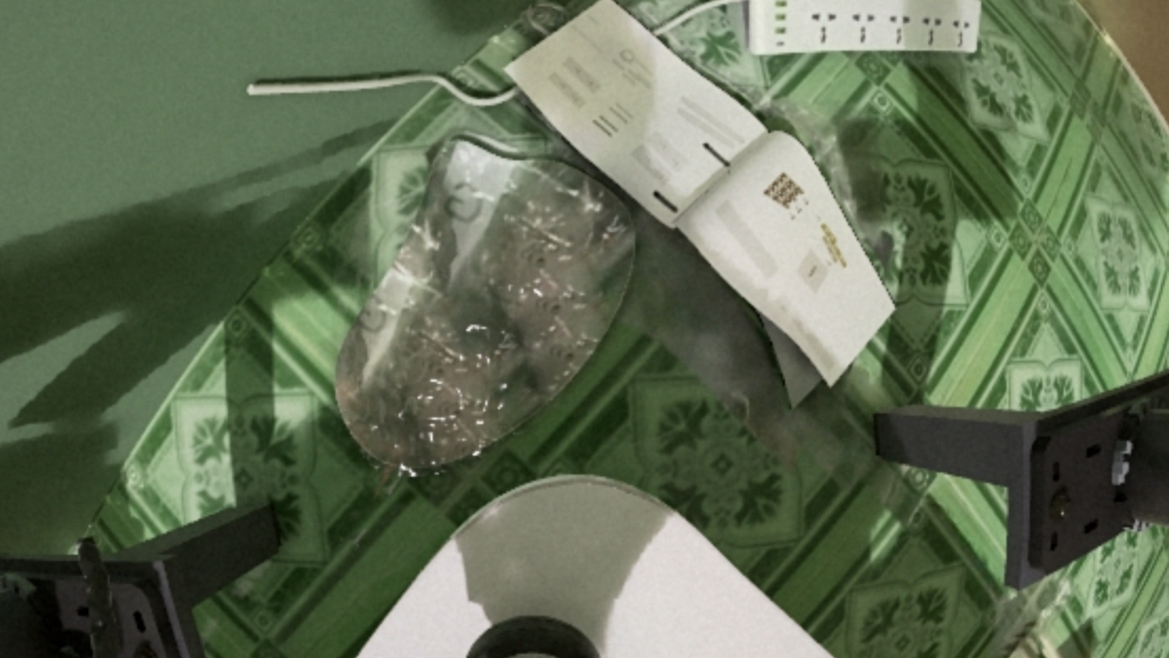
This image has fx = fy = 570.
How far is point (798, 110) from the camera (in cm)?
47.3
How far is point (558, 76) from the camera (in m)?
0.45
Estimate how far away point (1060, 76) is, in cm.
48.2
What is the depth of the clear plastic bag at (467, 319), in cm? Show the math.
True size: about 29.3 cm
Opposite edges: (415, 476), (526, 143)
Size in pixels = sqrt((526 - 415)^2 + (476 - 143)^2) = 351 px
Depth = focal length * true size / size in pixels = 570 * 29.3 / 351 = 47.6 cm
